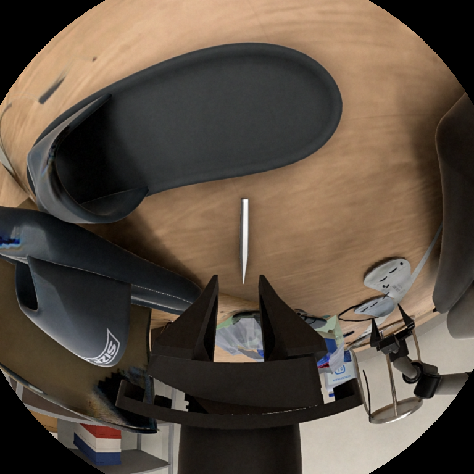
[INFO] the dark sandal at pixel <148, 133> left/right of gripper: left
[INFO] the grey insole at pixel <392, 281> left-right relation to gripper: right
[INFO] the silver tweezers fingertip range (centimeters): 4.5
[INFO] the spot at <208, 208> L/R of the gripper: left
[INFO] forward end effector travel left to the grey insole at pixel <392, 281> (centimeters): 6.5
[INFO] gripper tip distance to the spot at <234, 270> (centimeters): 7.7
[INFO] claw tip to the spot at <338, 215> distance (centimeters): 11.1
